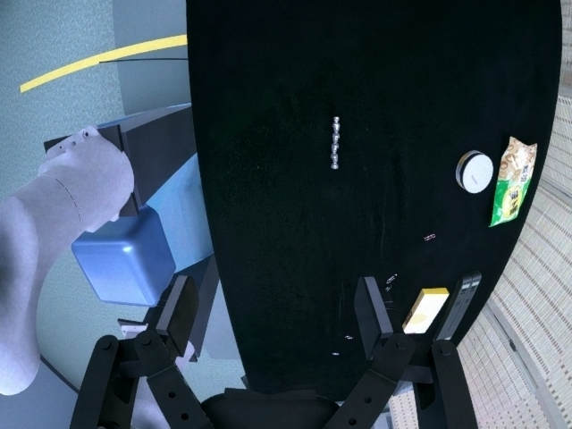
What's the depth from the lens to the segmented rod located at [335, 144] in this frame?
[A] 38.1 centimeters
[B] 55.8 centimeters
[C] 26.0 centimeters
A
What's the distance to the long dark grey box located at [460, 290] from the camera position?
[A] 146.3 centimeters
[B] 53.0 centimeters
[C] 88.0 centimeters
B
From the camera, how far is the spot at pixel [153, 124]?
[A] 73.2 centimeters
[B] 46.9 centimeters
B
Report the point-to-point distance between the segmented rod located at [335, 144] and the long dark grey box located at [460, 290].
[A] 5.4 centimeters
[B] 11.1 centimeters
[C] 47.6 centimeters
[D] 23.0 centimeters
C
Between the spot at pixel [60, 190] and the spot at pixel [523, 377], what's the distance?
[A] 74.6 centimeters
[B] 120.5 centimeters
B
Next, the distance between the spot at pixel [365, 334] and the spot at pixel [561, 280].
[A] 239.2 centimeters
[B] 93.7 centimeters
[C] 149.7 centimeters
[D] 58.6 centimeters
B
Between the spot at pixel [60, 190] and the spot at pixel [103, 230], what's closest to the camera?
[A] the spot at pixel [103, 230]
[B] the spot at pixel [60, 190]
B
